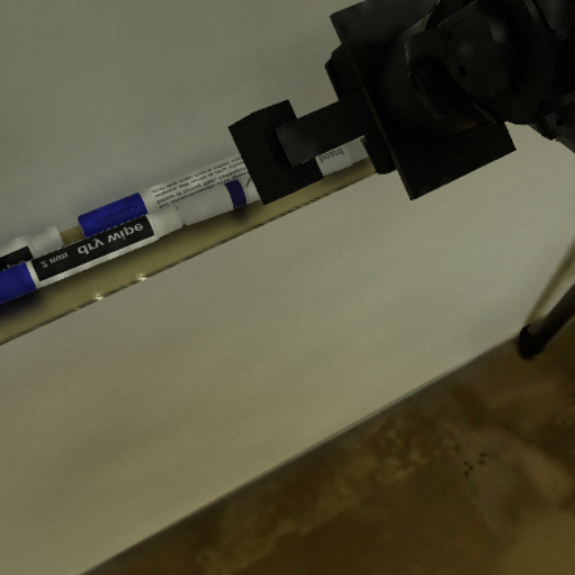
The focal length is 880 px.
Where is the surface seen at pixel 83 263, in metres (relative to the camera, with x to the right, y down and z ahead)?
(-0.124, -0.015, 0.539)

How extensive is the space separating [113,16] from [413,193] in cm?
17.7

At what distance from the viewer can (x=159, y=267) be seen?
0.553 meters

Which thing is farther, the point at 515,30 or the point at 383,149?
the point at 383,149

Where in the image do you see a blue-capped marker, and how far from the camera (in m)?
(101, 245), 0.541 m

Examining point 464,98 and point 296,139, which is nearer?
point 464,98

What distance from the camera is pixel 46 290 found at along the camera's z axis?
544 millimetres

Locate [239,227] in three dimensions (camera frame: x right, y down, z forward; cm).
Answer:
(-3.1, -3.9, 56.8)

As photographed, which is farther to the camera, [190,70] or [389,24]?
[190,70]

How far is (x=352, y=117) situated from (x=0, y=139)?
194mm

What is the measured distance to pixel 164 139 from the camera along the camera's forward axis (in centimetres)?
54.2

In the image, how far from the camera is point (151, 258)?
1.824 feet

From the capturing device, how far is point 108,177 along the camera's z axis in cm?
54.5

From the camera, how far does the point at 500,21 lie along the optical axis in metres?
0.304

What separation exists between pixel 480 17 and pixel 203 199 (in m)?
0.280

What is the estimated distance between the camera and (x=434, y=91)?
0.369 m

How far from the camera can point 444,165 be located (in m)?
0.447

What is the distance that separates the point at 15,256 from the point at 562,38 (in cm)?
36.0
